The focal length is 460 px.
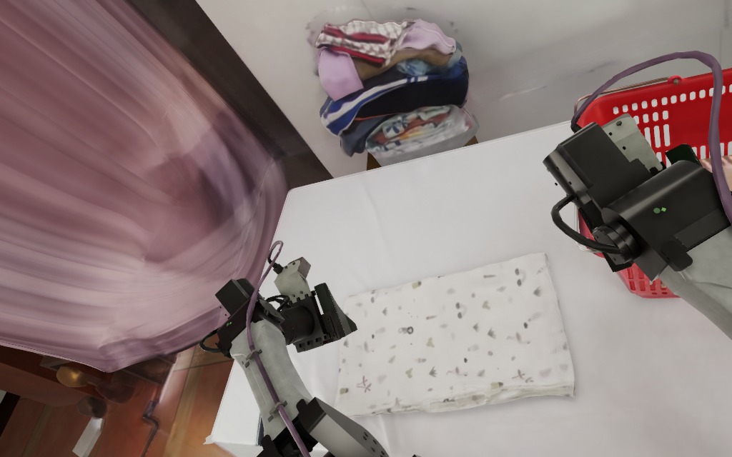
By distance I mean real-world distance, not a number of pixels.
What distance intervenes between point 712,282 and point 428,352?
0.694 m

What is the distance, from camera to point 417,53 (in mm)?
1326

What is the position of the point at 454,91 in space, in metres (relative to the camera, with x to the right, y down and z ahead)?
(0.262, -0.406, 1.372)

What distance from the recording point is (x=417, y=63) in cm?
136.2

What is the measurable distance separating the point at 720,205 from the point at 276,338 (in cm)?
49.7

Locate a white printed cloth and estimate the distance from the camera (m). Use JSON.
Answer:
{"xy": [522, 350], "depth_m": 0.863}

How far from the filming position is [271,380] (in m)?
0.536

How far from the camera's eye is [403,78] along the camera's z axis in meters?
1.380

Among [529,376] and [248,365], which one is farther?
[529,376]

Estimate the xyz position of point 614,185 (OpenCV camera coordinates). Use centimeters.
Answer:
(21.6, -3.8, 40.2)

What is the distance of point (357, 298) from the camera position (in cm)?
113.0

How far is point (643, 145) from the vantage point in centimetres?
48.1

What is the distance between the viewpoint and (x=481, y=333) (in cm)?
92.8

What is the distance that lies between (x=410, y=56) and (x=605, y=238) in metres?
1.090

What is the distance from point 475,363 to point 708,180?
64.2 centimetres

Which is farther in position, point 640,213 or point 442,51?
point 442,51

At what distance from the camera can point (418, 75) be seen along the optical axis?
1372mm
